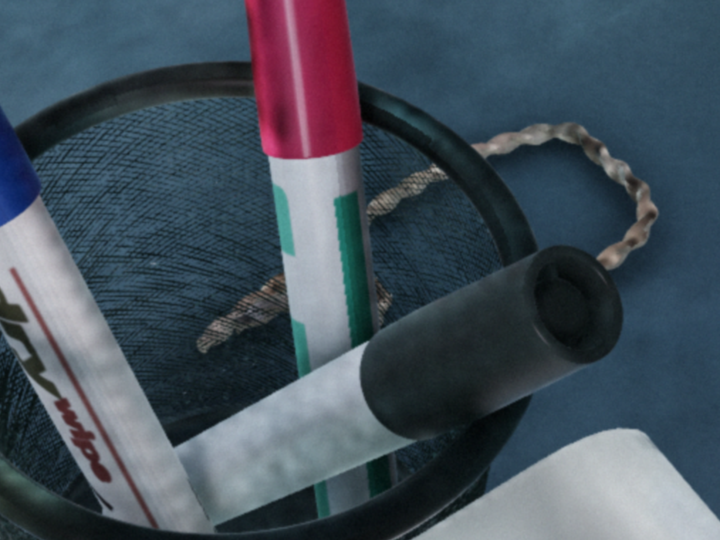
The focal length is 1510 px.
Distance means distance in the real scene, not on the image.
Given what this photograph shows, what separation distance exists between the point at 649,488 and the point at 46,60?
0.26m

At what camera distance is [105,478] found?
228 mm

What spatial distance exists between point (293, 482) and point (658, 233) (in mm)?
146

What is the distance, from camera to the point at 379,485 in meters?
0.24

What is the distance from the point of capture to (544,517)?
142 millimetres

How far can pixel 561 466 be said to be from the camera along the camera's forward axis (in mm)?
145

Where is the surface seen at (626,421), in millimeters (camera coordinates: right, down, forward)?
(55, 31, 311)

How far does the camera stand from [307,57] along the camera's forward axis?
8.49 inches

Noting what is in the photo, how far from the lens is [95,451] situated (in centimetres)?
22.5

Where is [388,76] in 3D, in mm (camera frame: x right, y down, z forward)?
(7, -48, 373)

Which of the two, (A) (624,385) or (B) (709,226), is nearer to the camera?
(A) (624,385)

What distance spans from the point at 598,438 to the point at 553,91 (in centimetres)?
23.1

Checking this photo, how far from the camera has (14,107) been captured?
0.36 m

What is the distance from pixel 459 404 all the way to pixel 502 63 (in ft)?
0.67

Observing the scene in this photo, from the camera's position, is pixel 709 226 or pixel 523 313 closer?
pixel 523 313

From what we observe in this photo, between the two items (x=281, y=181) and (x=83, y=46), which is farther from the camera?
(x=83, y=46)

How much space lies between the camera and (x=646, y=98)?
0.37m
